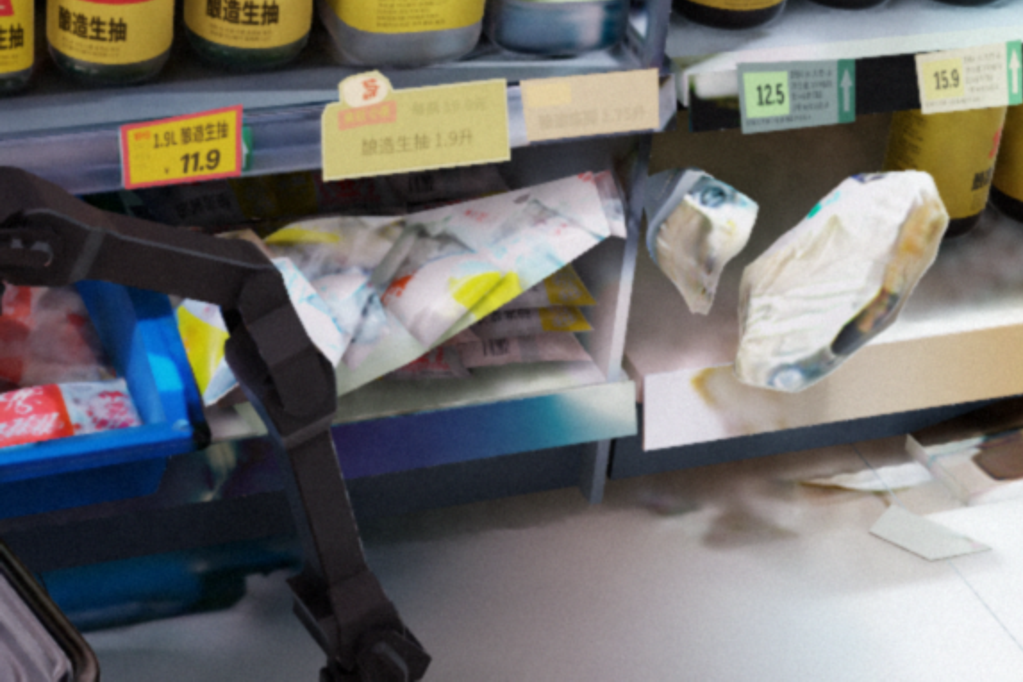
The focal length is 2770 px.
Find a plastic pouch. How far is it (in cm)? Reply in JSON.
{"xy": [432, 307], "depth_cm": 229.0}
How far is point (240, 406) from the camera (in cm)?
231.3
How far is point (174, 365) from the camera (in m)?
2.203
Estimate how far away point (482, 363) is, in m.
2.392
